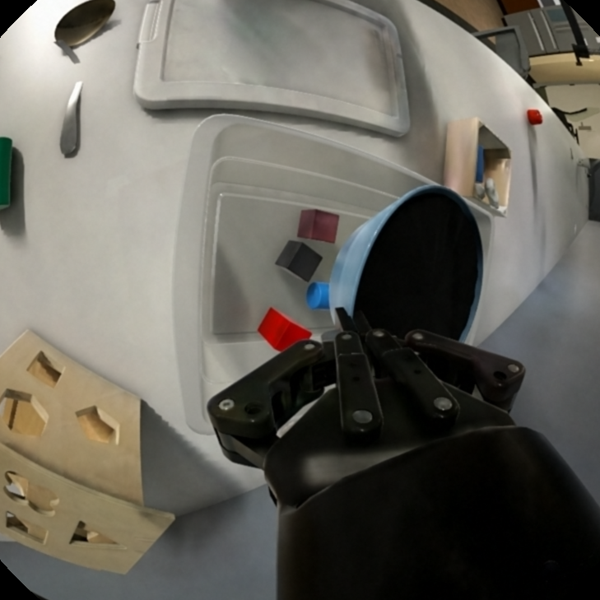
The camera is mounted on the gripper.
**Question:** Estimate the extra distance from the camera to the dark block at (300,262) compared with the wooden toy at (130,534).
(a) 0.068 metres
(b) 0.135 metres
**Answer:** (b)

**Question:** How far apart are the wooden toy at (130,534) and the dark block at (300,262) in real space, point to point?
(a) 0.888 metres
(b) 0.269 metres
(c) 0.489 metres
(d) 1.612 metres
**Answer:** (b)

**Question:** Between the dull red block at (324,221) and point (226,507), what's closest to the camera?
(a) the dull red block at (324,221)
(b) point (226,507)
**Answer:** (a)

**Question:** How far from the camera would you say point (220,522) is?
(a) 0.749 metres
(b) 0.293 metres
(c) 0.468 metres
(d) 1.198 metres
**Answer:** (b)

